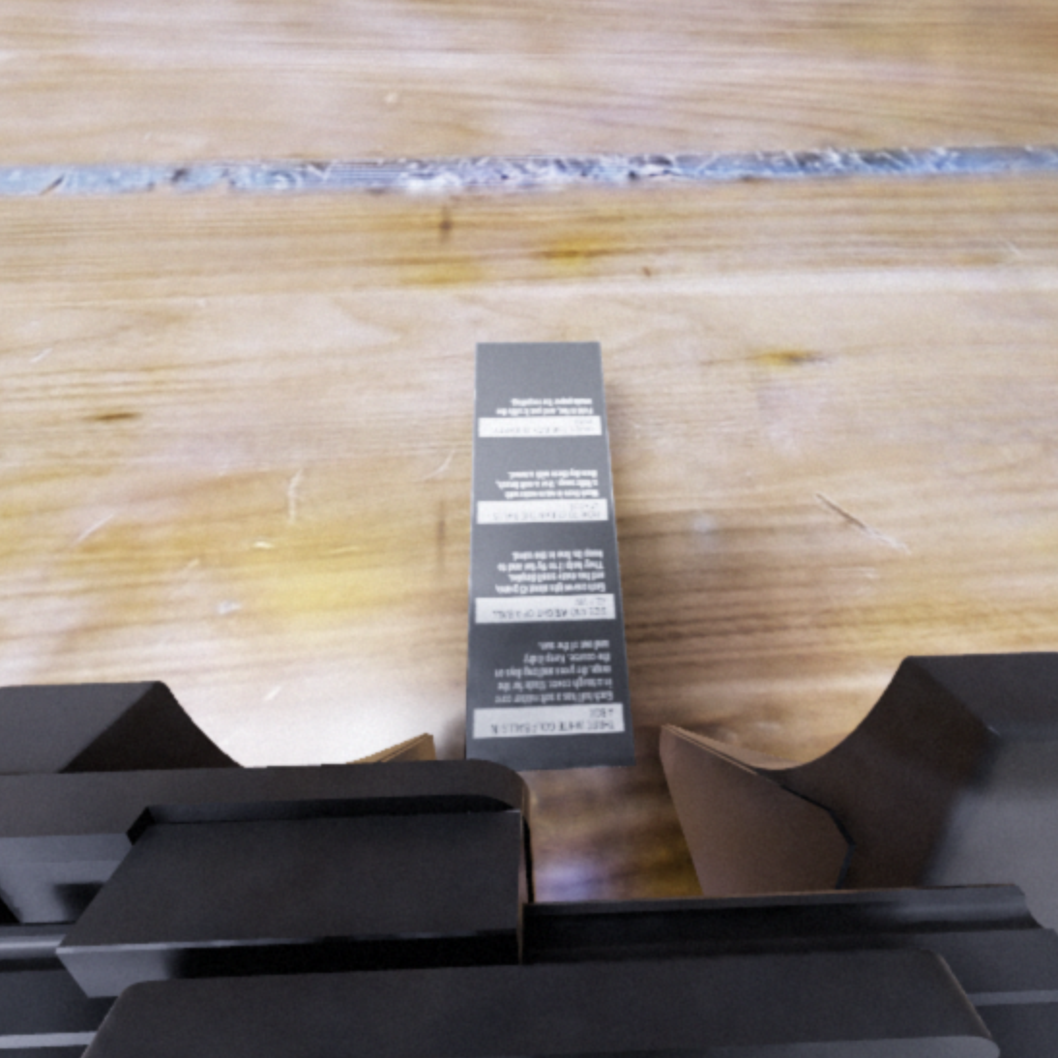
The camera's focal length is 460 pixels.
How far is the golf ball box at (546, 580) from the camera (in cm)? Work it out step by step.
Real size ~ 12.7 cm
Edge pixels: (541, 342), (550, 769)
Apparent size = sqrt((550 - 541)**2 + (769 - 342)**2) = 427 px
Distance from the camera = focal length * real size / apparent size = 460 * 12.7 / 427 = 13.7 cm
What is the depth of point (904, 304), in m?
0.221
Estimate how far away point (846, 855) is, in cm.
6.1
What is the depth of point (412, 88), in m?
0.262
